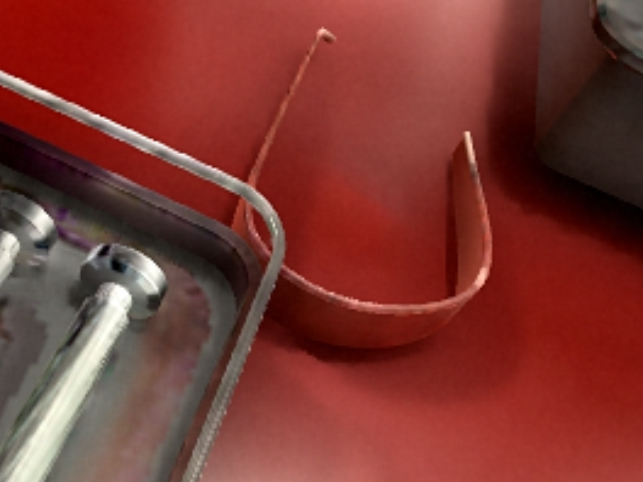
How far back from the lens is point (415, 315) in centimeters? 8.0 centimetres.
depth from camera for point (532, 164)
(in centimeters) I'd say 11.2 centimetres.
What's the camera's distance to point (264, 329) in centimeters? It's about 8.1 centimetres away.
